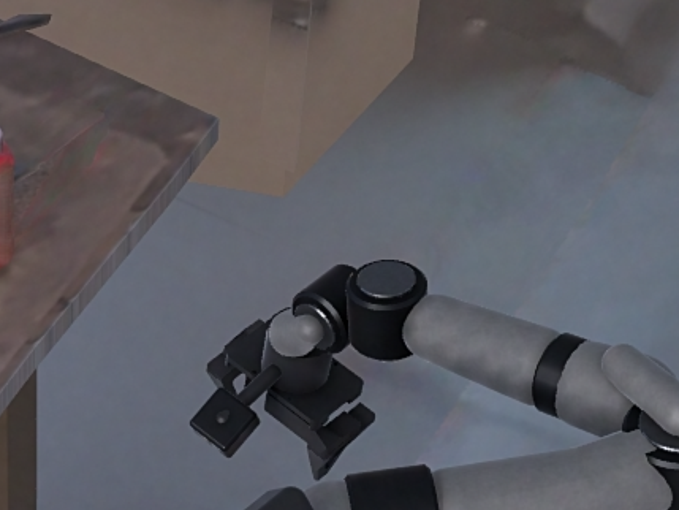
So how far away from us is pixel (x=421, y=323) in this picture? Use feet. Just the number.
7.6

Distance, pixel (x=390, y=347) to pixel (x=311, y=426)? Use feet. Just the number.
0.5

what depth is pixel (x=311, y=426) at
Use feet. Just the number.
8.1

